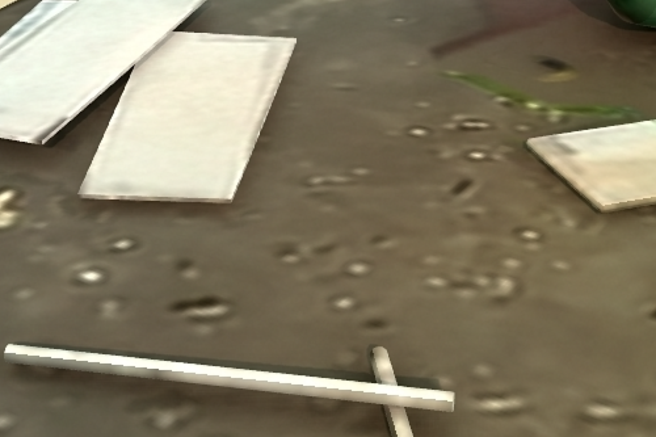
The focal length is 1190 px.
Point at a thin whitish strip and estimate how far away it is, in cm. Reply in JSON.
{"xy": [274, 381], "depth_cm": 11.4}
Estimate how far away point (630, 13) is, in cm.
20.2
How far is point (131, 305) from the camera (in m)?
0.132
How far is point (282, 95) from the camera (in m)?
0.184
